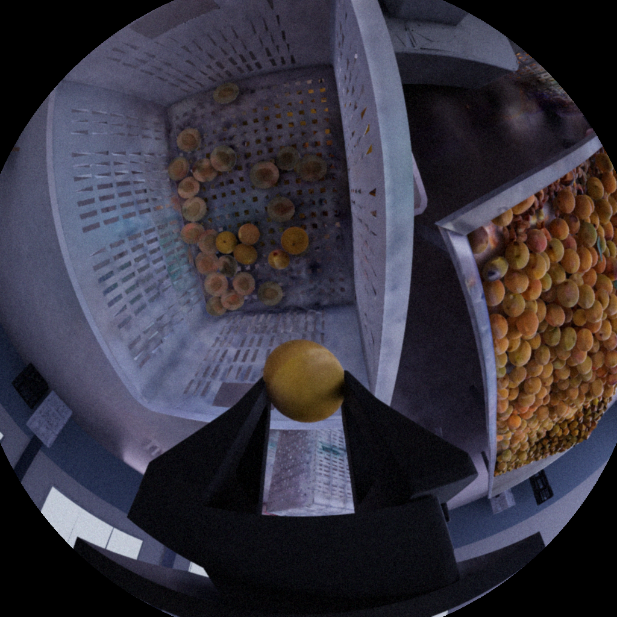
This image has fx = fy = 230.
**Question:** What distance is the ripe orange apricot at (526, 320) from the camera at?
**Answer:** 25.6 centimeters

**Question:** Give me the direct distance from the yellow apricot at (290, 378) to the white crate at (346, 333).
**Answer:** 29.8 centimeters

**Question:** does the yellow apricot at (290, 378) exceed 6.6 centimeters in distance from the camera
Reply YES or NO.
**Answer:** YES

